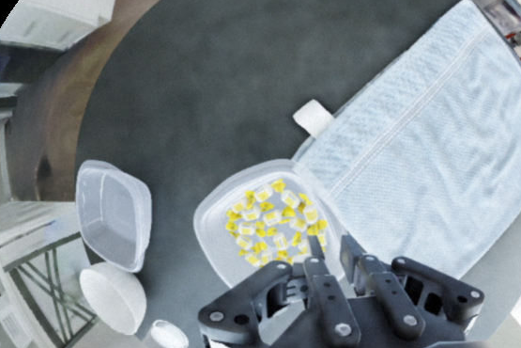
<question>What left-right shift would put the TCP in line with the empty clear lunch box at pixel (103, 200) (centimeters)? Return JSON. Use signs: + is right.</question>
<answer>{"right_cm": -37.8}</answer>
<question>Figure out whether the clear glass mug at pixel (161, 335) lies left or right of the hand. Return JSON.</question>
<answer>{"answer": "left"}</answer>
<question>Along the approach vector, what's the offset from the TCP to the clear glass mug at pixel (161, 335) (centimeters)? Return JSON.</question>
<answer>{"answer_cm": 13.8}</answer>
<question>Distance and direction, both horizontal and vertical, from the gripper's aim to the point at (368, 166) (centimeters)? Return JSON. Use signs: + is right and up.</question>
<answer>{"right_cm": 7.2, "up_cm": 4.9}</answer>
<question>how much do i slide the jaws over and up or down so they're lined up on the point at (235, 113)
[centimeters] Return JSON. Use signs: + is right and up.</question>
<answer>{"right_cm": -9.7, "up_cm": 11.6}</answer>
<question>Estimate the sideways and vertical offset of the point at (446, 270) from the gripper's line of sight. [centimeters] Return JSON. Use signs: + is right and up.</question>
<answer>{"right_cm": 23.1, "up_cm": -10.9}</answer>
